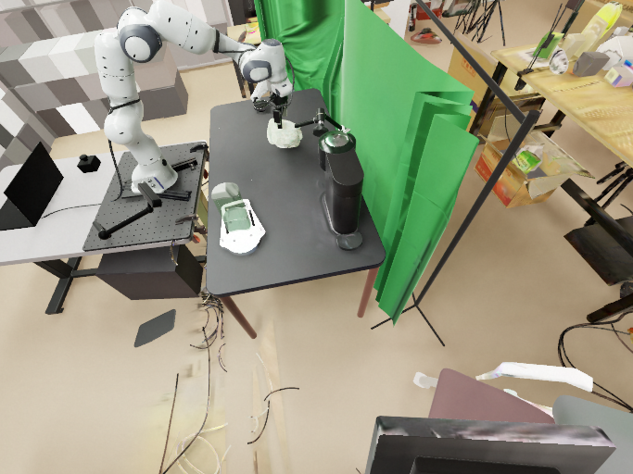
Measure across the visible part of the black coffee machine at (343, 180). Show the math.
True size ≈ 44.4 cm
Endpoints: (336, 130), (353, 249)
Size in the image = √((353 − 336)² + (249 − 130)²) = 120 px
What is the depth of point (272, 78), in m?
1.15
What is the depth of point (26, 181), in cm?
131.4
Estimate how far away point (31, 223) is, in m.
1.39
